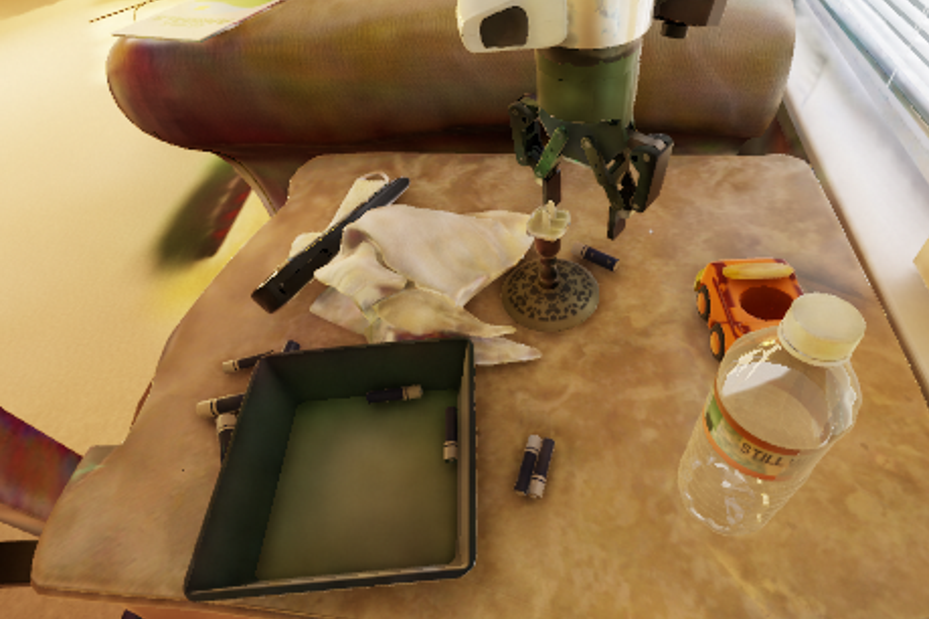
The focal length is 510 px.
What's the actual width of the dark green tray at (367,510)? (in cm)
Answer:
17.3
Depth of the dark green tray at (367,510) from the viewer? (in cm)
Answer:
36.0
